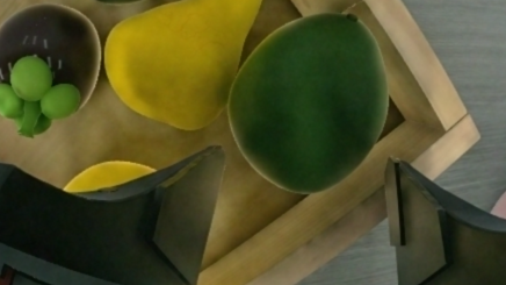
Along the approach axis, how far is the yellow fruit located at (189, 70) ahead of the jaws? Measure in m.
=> About 0.012 m.
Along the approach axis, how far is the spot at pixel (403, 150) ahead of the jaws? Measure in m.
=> About 0.017 m.
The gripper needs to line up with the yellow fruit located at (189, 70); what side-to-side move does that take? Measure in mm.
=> Best guess: 47 mm to the left.
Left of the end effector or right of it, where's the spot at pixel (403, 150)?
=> Confirmed: right.
